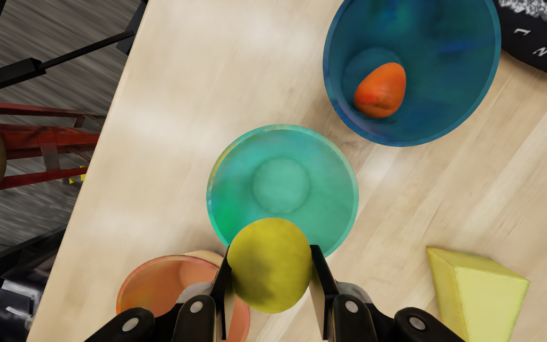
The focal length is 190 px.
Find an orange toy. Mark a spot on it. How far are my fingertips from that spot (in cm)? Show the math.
Where the fingertips would meet: pixel (273, 258), depth ≈ 11.3 cm
Orange toy: pixel (372, 90), depth ≈ 15.0 cm
Ahead = object depth − fingertip depth = 15.0 − 11.3 = 3.7 cm
Right of the fingertips ≈ 7.7 cm
Down from the fingertips ≈ -11.4 cm
Total distance = √(ahead² + right² + down²) = √(3.7² + 7.7² + (-11.4)²) = 14.2 cm
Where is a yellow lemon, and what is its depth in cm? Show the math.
Position in the image: (283, 272)
Edge pixels: (231, 273), (311, 258)
Span in pixels = √((311 − 231)² + (273 − 258)²) = 81 px
Physical span ≈ 3.9 cm
Distance = focal length × physical span ÷ span in pixels = 190 × 3.9 ÷ 81 = 9.1 cm
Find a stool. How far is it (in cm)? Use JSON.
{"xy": [28, 138], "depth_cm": 63.5}
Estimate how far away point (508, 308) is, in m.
0.19
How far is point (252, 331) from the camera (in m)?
0.24
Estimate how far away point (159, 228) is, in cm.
22.0
